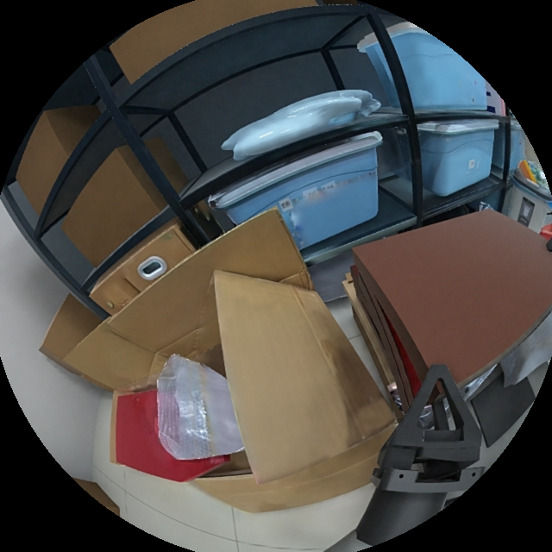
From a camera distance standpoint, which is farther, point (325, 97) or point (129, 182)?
point (129, 182)

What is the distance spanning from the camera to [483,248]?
0.595 ft

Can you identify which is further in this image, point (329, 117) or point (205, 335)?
point (205, 335)

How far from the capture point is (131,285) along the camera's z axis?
20.61 inches

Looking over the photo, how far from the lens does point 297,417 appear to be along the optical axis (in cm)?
23.9

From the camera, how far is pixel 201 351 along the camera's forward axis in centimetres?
62.8

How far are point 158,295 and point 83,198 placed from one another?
41.6 cm

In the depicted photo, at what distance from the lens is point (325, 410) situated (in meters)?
0.270

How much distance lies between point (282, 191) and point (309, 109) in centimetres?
20.9

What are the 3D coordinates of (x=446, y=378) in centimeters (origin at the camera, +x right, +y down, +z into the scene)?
(13.2, 7.9, 9.8)

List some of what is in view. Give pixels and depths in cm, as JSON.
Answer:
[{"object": "blue storage bin", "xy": [312, 207], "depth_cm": 50.0}, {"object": "large cardboard carton", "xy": [227, 295], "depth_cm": 39.1}, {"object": "bag", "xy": [288, 125], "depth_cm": 32.7}, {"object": "brown lid", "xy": [438, 275], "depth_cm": 19.1}]

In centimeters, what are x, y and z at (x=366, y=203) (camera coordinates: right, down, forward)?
(26.8, -21.4, 52.0)

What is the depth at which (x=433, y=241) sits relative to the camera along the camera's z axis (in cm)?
24.9

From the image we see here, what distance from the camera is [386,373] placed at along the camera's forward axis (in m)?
0.359

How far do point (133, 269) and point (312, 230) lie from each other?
549 mm

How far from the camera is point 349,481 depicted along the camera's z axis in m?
0.297

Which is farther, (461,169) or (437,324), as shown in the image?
(461,169)
